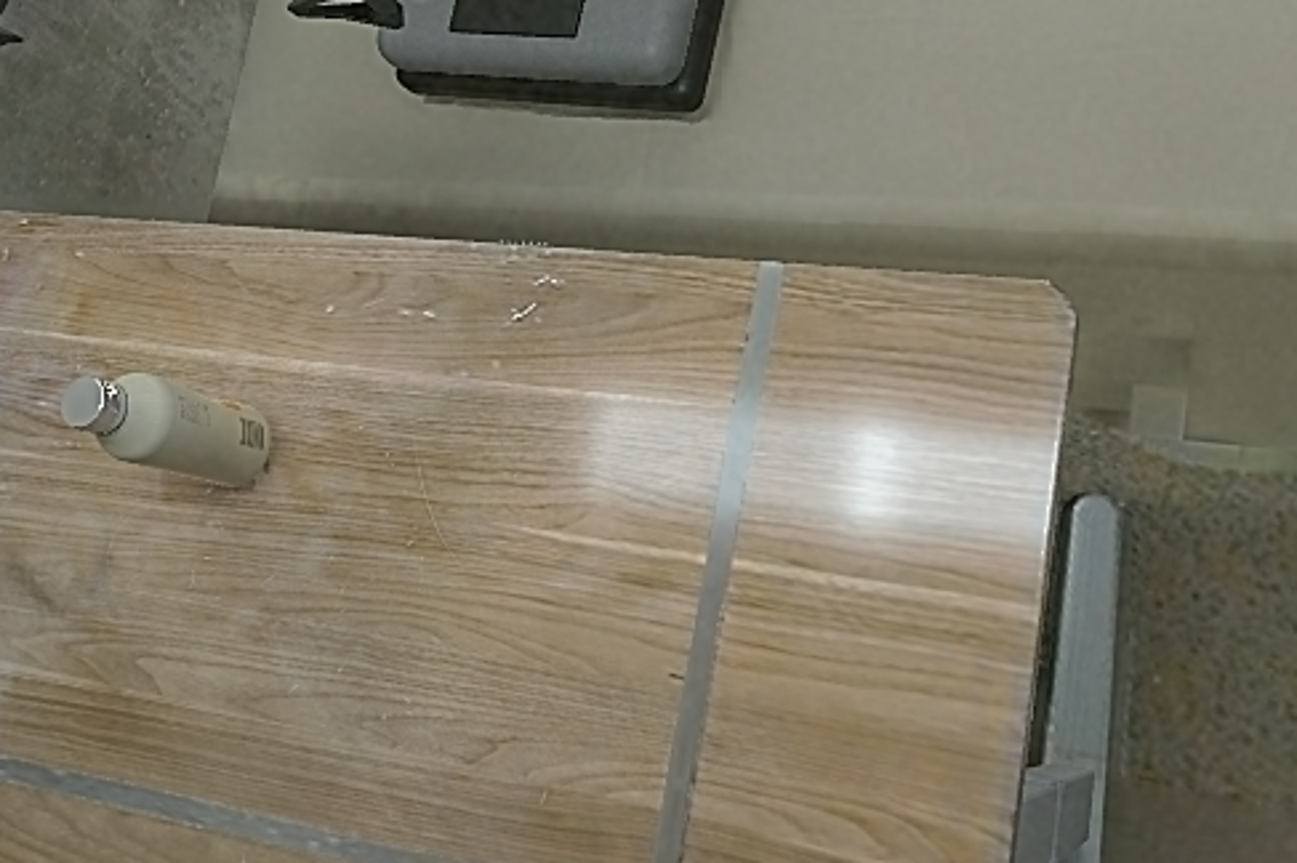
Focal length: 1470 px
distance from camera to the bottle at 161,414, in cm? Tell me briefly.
It's about 106 cm away.

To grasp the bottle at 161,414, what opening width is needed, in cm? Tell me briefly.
Looks like 6 cm.

